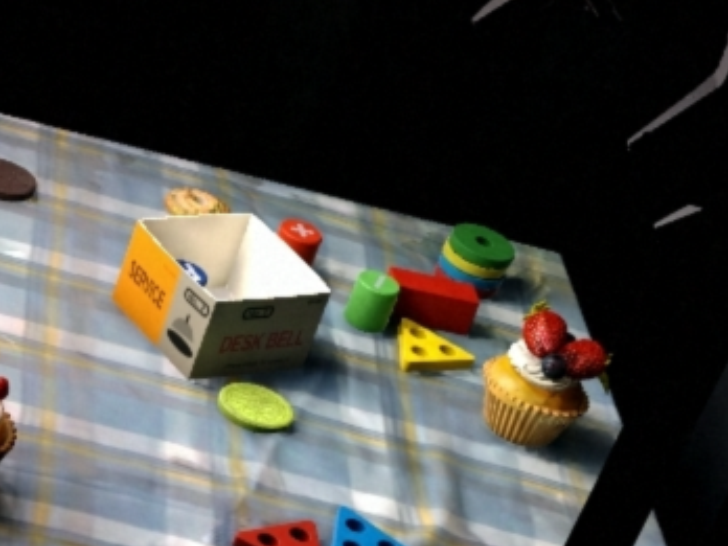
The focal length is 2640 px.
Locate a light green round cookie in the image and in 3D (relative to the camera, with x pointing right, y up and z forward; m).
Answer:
(252,408), at (-0.064, -0.078, 1.516)

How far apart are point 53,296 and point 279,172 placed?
24.83 inches

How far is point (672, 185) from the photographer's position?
74.6cm

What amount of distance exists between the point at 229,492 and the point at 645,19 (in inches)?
33.22

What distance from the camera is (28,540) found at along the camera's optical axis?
1342 mm

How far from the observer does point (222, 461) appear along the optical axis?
146.9 centimetres

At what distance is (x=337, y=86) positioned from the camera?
213.9 cm

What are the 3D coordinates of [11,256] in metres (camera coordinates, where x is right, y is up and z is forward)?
(-0.211, 0.010, 1.587)

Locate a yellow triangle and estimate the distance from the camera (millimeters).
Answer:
(434, 354), 1640 millimeters

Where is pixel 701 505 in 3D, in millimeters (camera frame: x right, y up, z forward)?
(245, -169, 1914)

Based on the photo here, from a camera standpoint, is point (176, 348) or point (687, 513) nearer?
point (176, 348)

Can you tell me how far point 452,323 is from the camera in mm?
1687

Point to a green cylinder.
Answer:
(358,312)

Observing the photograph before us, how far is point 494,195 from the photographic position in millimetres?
2239

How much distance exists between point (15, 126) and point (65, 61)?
41.0 cm

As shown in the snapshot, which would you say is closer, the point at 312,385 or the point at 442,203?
the point at 312,385

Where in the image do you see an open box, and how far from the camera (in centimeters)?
(222,323), 152.0 centimeters

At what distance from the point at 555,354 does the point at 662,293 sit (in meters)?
0.780

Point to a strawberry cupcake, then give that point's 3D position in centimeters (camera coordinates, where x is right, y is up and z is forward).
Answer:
(540, 385), at (10.5, -6.7, 157.4)

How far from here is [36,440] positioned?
142.5 centimetres

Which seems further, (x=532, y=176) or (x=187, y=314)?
(x=532, y=176)

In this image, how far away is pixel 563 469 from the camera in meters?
1.589
